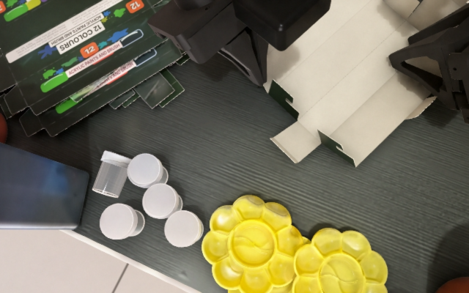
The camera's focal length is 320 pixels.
Q: 0.5 inches of clearance, enough for the small clear pot near (111,184)? Yes or no?
A: no
Q: What's the depth to the yellow flower palette near (248,237)? (in inches)
A: Depth: 11.1 inches.
Q: What is the distance between the camera and the small clear pot near (111,184)? (in inches)
A: It's about 11.4 inches away.
Q: What's the distance from my viewpoint to the flattened printed box near (150,91)? (in inches)
A: Somewhere near 13.1 inches.
